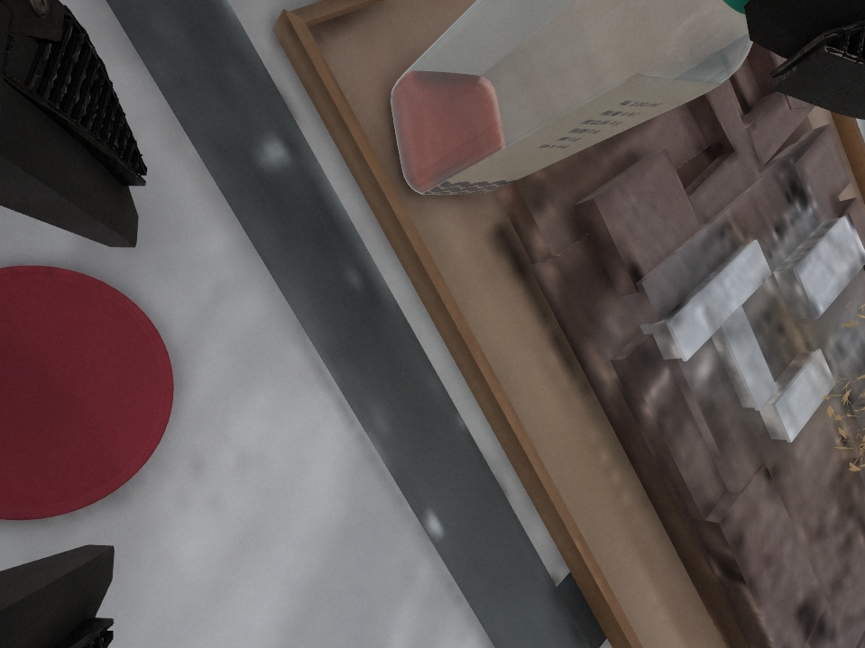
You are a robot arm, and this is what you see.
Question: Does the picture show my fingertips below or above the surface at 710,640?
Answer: The fingertips appear above the surface at 710,640 in the picture.

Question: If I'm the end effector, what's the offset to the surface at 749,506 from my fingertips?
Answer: Roughly 261mm right, 60mm down and 177mm forward.

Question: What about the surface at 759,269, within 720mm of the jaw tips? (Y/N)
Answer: Y

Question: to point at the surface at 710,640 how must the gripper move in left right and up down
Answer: 251mm right and 147mm down, then it's aligned.

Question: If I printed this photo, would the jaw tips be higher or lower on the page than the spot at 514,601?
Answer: The jaw tips are higher in the photo.

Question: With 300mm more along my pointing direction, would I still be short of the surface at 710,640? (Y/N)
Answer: N

